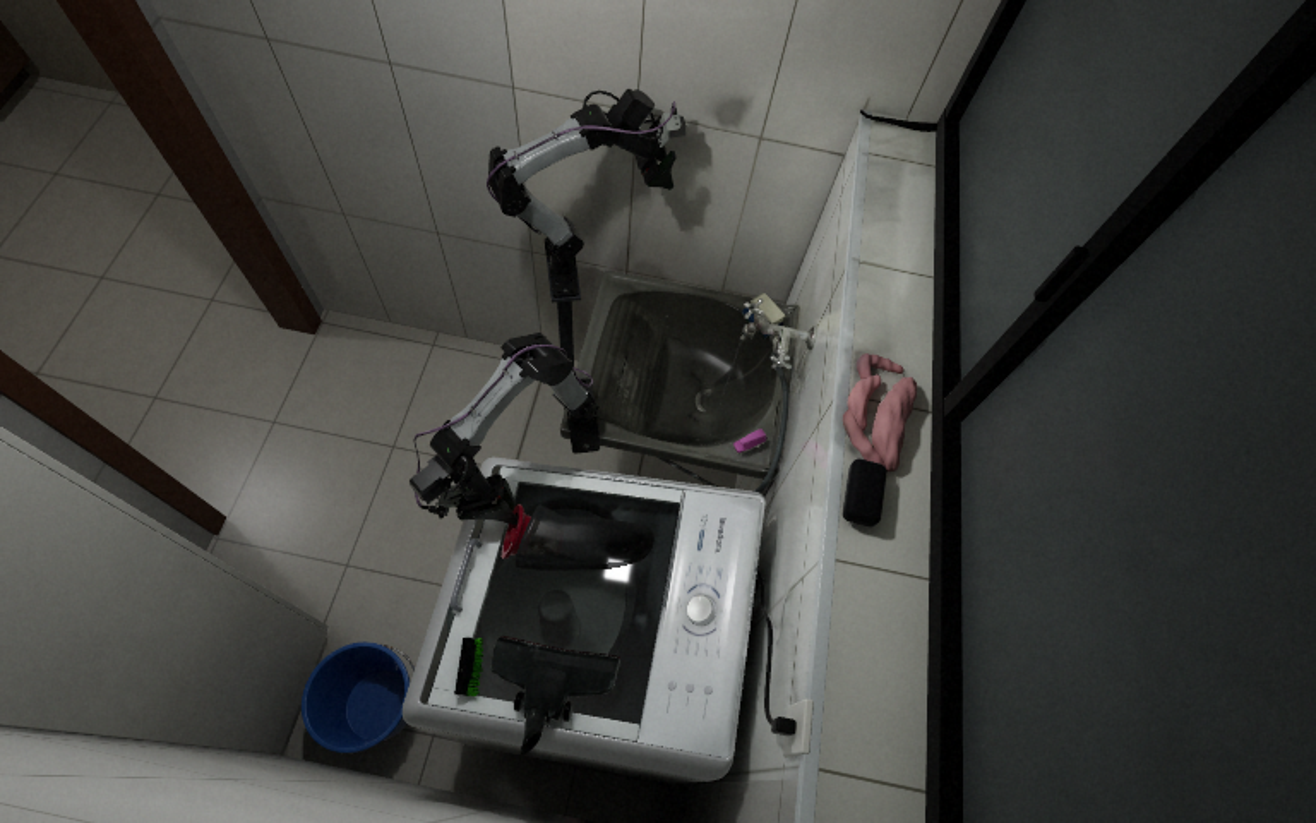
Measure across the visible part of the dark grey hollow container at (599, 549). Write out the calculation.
True size ≈ 25.2 cm
Edge pixels: (522, 534), (644, 558)
Size in pixels = √((644 − 522)² + (558 − 534)²) = 124 px
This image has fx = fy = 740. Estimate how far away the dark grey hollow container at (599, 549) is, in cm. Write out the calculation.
Distance = focal length × true size ÷ size in pixels = 740 × 25.2 ÷ 124 = 150.4 cm
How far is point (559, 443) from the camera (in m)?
2.753
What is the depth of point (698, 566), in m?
1.545
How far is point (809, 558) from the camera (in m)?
1.288
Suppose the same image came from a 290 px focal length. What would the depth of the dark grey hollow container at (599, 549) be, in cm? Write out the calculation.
Distance = focal length × true size ÷ size in pixels = 290 × 25.2 ÷ 124 = 58.9 cm
